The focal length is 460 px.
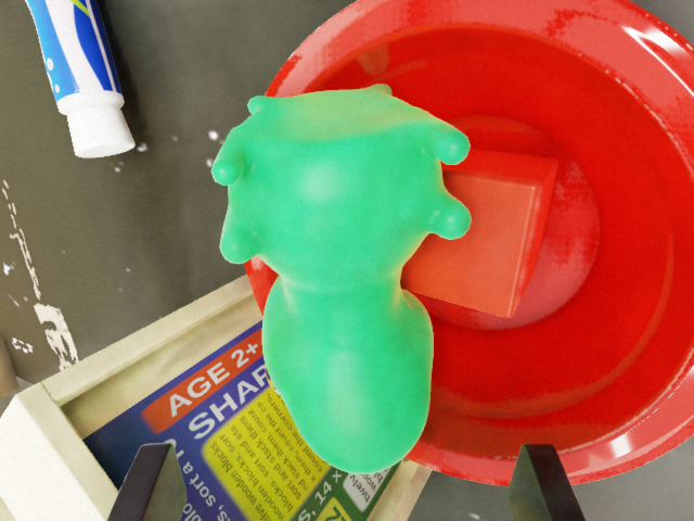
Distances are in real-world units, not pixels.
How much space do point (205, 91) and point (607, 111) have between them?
193 mm

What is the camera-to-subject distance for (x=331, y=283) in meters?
0.125

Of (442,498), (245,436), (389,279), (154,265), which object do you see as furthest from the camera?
(154,265)

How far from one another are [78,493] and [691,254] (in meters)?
0.191

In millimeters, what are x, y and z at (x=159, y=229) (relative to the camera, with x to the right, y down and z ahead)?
(-122, -20, 303)

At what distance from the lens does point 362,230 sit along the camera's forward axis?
111 mm

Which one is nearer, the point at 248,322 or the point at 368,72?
the point at 368,72

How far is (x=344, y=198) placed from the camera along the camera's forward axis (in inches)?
4.17

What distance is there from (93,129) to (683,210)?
10.15 inches

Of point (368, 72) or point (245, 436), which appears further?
point (245, 436)

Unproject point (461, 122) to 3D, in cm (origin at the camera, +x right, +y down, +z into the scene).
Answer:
(4.5, -5.5, 18.4)

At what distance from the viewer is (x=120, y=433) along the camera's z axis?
169mm

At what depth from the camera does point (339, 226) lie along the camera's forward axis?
4.28 inches

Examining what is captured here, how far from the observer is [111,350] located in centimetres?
16.7

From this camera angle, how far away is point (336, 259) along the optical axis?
11.5 centimetres

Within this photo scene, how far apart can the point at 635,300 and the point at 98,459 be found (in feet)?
0.619

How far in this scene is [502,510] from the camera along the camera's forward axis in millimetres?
242
